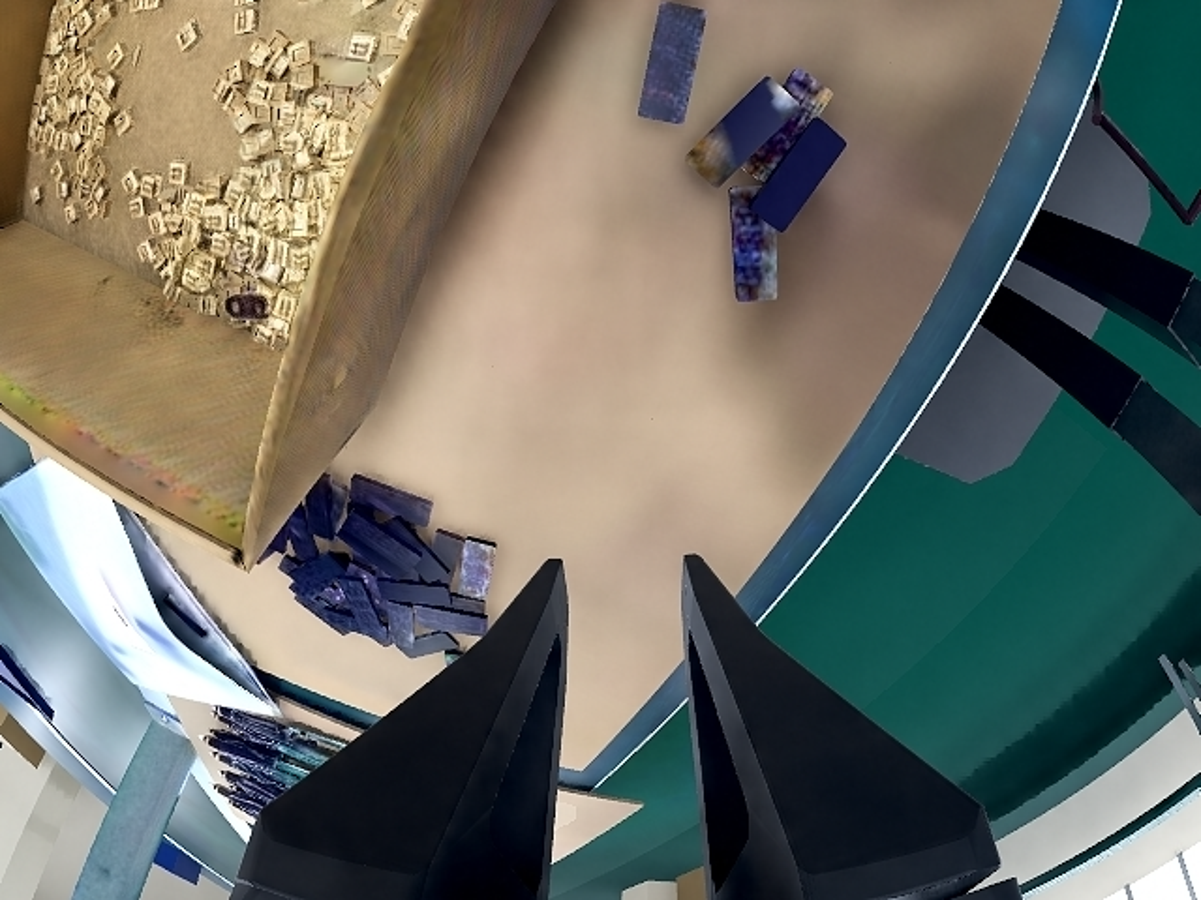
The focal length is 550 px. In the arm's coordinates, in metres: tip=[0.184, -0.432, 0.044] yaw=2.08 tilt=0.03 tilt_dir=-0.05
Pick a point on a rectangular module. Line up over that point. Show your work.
Rectangular module: pixel (755, 242)
Where the gripper would land: (625, 443)
Error right in the picture ≈ 0.033 m
Error up in the picture ≈ 0.056 m
Picture right, in the arm's axes = (cos(yaw), sin(yaw)) = (cos(2.08), sin(2.08)) = (-0.487, 0.873)
Picture up, in the arm's axes = (-sin(yaw), cos(yaw)) = (-0.873, -0.487)
Move = error right * picture right + error up * picture up = 0.033 * (-0.487, 0.873) + 0.056 * (-0.873, -0.487) = (-0.065, 0.002) m
New position = tip + move = (0.184, -0.432) + (-0.065, 0.002) = (0.119, -0.430) m
Length of the move = sqrt((-0.065)^2 + 0.002^2) = 0.065 m
Already lined up (within 0.02 m)? 0.065 >= 0.02, so no
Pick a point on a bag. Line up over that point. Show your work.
Bag: pixel (158, 647)
Where the gripper would land: (625, 443)
Error right in the picture ≈ -0.242 m
Error up in the picture ≈ -0.104 m
Picture right, in the arm's axes = (cos(yaw), sin(yaw)) = (cos(2.08), sin(2.08)) = (-0.487, 0.873)
Picture up, in the arm's axes = (-sin(yaw), cos(yaw)) = (-0.873, -0.487)
Move = error right * picture right + error up * picture up = -0.242 * (-0.487, 0.873) + (-0.104) * (-0.873, -0.487) = (0.209, -0.161) m
New position = tip + move = (0.184, -0.432) + (0.209, -0.161) = (0.393, -0.593) m
Length of the move = sqrt(0.209^2 + (-0.161)^2) = 0.264 m
Already lined up (within 0.02 m)? 0.264 >= 0.02, so no
